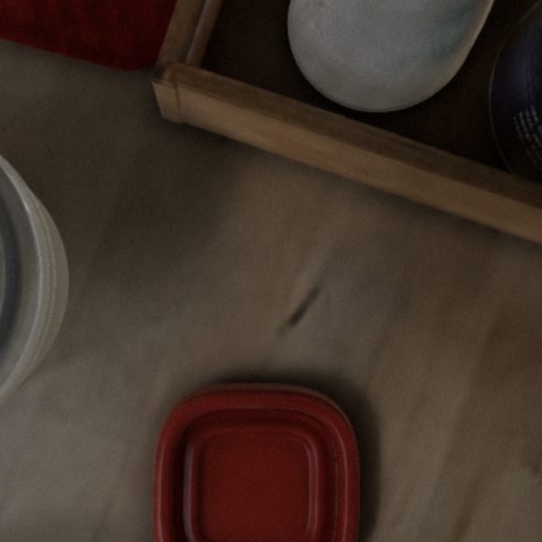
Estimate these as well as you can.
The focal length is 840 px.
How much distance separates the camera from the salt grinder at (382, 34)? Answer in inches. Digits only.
9
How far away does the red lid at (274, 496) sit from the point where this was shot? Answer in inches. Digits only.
11
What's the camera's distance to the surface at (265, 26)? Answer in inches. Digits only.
11
